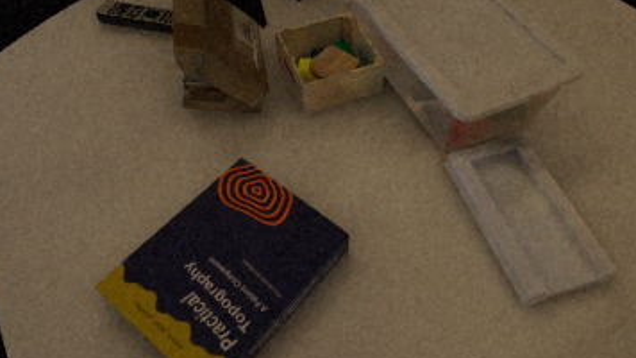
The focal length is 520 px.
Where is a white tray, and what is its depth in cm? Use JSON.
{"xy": [522, 190], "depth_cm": 69.6}
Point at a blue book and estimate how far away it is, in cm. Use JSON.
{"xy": [202, 256], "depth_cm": 61.3}
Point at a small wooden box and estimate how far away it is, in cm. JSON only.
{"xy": [372, 70], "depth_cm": 78.1}
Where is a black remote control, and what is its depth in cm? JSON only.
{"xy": [158, 18], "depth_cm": 91.2}
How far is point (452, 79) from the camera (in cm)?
67.9
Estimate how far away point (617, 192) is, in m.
0.707
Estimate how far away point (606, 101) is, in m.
0.805
